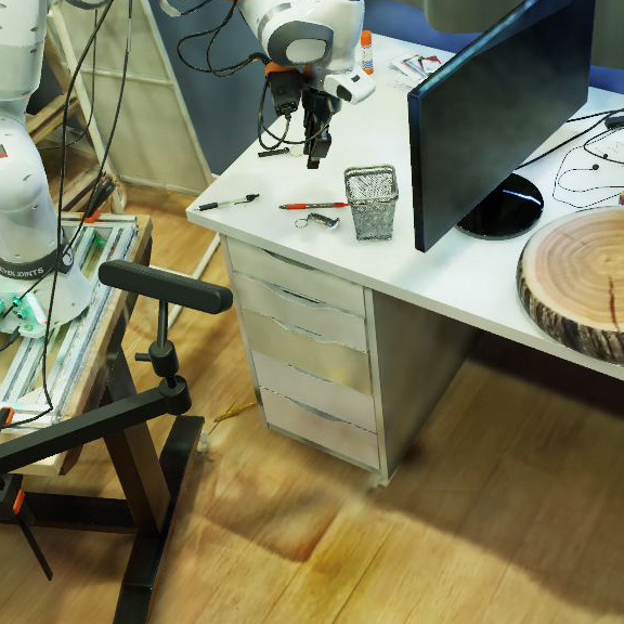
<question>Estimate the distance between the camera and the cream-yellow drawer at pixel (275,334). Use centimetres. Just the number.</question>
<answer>228</answer>
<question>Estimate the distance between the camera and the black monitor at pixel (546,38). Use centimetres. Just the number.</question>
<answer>182</answer>
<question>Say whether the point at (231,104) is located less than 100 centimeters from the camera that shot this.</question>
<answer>no</answer>
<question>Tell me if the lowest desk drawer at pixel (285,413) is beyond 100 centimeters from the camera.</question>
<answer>yes</answer>
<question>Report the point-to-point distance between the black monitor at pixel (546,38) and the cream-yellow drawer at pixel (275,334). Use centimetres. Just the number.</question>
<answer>86</answer>
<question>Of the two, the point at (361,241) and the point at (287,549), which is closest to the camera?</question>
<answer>point at (361,241)</answer>
